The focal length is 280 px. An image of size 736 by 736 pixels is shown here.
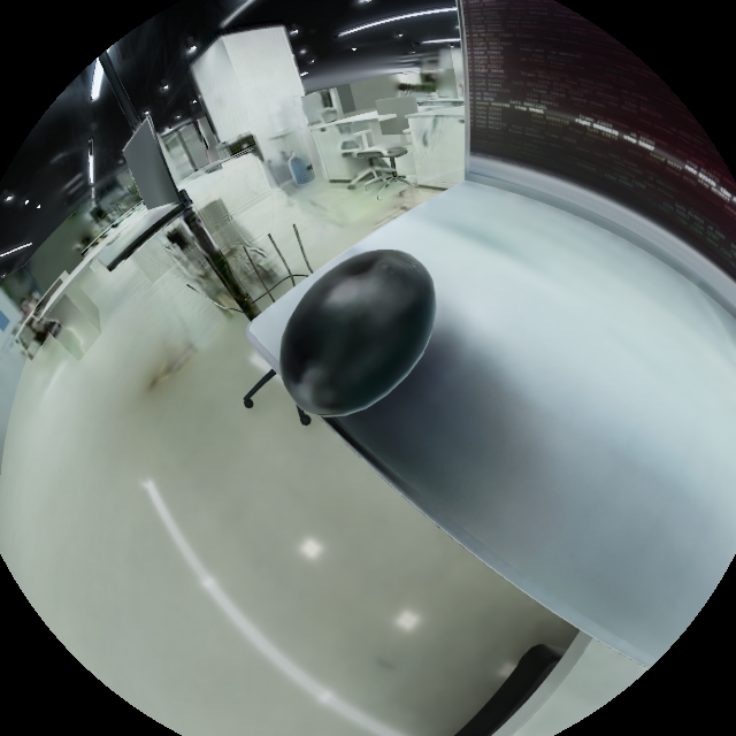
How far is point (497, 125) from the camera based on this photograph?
5.85 inches

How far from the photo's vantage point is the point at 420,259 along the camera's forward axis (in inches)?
5.81

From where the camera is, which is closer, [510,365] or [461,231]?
[510,365]

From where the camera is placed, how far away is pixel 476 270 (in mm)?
134

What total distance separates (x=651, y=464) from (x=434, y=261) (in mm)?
142

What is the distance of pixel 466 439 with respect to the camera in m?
0.090

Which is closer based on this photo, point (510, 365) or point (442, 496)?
point (442, 496)

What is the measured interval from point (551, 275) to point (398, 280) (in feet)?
0.305

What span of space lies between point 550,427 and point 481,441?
1.05 inches

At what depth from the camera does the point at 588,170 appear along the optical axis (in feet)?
0.403

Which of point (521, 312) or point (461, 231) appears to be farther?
point (461, 231)

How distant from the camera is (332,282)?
9.7cm

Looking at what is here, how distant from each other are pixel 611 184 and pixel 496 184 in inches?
3.91

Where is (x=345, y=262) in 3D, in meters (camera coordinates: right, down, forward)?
(-0.009, -0.041, 0.106)

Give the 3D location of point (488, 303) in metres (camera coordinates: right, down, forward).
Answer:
(0.055, -0.030, 0.121)

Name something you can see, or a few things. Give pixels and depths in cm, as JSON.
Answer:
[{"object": "black mouse", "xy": [393, 321], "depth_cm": 9.0}]

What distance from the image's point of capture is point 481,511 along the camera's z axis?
75 millimetres

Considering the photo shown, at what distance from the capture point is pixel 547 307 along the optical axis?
113 millimetres
